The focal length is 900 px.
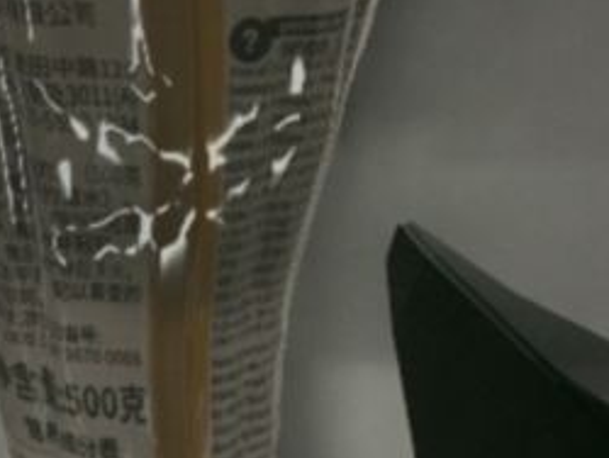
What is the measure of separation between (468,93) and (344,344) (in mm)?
61

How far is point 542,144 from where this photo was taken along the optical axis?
167 millimetres

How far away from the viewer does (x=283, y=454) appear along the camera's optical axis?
8.37 inches

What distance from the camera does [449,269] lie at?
0.121m

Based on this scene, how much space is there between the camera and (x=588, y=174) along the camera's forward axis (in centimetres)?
17.1

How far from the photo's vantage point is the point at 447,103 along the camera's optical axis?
16.0 cm

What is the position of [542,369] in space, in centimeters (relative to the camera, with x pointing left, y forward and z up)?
(-2.3, 9.0, -1.4)

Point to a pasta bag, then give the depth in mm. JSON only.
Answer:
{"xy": [125, 166], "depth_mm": 123}

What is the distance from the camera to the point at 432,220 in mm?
175

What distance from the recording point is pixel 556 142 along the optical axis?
0.547 ft

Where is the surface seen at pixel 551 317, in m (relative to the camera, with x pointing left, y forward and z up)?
(-0.027, 0.104, -0.010)

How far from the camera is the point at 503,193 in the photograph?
172 millimetres
